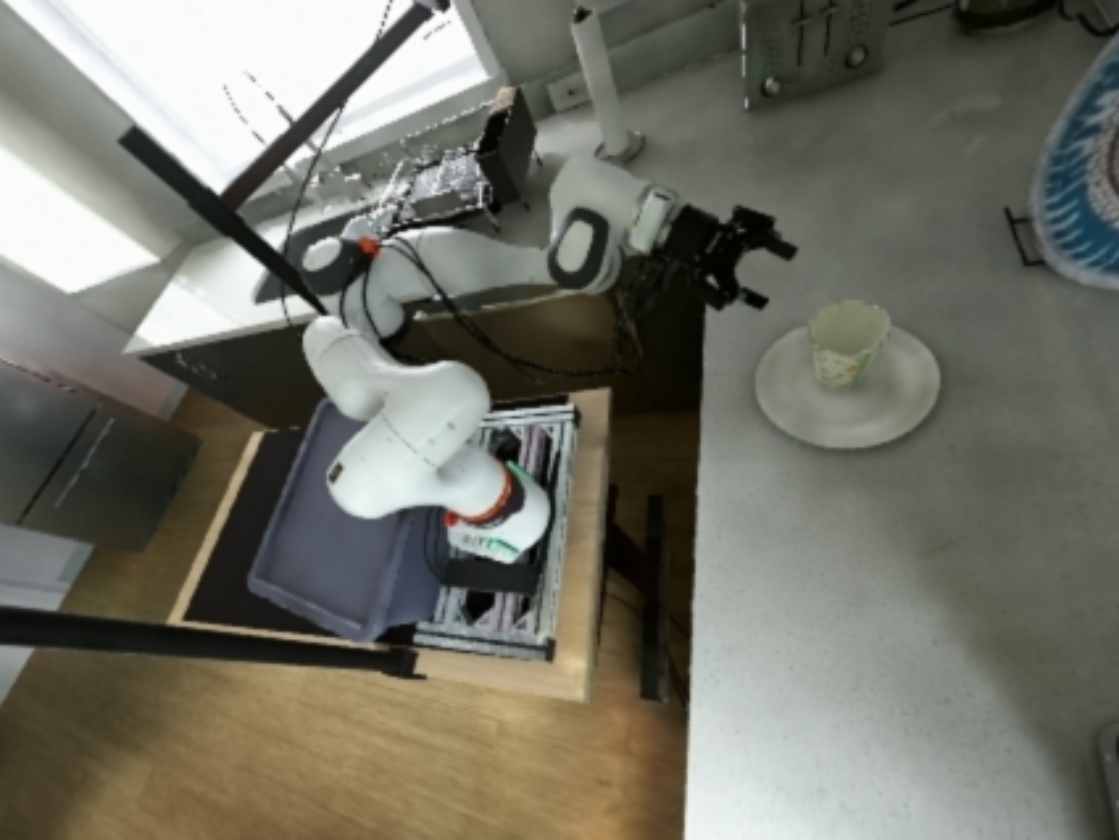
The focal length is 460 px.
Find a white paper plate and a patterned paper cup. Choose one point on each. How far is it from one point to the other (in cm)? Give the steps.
White paper plate: pixel (830, 417), depth ≈ 67.2 cm
Patterned paper cup: pixel (835, 343), depth ≈ 68.2 cm
Difference across the image ≈ 11.1 cm
Depth difference = 68.2 − 67.2 = 1.0 cm
Straight-line distance = √(difference across the image² + depth difference²) = √(11.1² + 1.0²) = 11.1 cm
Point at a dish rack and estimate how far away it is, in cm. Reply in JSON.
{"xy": [451, 201], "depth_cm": 118.7}
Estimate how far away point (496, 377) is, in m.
1.67
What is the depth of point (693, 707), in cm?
58.2
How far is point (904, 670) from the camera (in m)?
0.52
